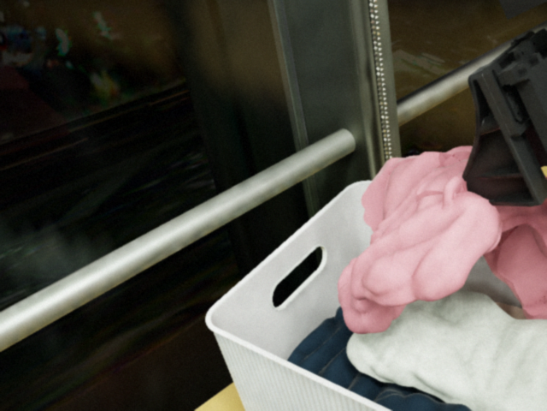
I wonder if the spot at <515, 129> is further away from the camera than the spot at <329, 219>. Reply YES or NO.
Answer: NO
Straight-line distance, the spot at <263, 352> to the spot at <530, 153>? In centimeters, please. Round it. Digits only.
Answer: 27
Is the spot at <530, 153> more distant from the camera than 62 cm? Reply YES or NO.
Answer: NO
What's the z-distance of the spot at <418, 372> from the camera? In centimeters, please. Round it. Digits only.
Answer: 53
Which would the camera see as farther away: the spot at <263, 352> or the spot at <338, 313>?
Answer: spot at <338, 313>
